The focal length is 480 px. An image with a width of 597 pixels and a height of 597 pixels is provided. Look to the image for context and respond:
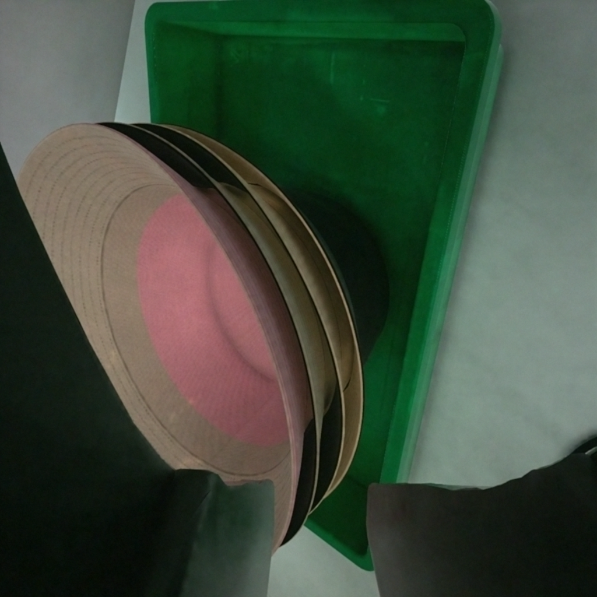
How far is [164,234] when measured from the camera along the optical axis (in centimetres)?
33.6

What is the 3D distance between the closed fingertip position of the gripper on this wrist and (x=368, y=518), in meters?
0.014

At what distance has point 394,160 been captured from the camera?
312 millimetres

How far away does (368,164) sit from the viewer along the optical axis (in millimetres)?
325

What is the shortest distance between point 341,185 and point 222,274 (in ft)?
0.375

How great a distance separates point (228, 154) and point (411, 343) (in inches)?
5.69

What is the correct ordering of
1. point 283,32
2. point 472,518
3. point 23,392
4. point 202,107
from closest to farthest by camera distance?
point 23,392
point 472,518
point 283,32
point 202,107

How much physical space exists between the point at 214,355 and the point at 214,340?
0.012 metres

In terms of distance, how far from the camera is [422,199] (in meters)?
0.307

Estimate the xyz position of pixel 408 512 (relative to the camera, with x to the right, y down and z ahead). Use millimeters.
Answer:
(16, 31, 70)

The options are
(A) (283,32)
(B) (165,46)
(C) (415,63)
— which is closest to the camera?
(C) (415,63)

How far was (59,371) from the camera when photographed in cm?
2.0

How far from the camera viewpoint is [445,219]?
240 mm

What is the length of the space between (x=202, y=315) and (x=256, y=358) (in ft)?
0.185

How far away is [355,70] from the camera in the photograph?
1.017ft

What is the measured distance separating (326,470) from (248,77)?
0.292 m

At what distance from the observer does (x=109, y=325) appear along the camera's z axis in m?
0.346

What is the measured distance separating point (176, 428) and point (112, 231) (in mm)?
144

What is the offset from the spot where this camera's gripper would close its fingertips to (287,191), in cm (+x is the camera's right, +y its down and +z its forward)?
(-1.1, -10.2, 18.7)

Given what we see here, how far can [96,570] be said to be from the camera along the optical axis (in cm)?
2.4

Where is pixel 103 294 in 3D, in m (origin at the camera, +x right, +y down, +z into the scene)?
(-0.138, -0.003, 0.338)

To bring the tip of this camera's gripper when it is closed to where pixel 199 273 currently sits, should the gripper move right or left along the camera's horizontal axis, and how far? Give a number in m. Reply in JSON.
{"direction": "left", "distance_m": 0.083}

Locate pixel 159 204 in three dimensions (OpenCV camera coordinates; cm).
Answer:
(-8.7, -5.9, 30.1)

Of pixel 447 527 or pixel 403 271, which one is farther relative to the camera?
pixel 403 271

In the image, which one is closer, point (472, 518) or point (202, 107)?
point (472, 518)

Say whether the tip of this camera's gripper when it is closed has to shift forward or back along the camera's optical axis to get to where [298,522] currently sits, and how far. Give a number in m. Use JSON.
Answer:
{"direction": "forward", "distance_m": 0.125}

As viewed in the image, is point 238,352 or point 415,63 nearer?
point 415,63
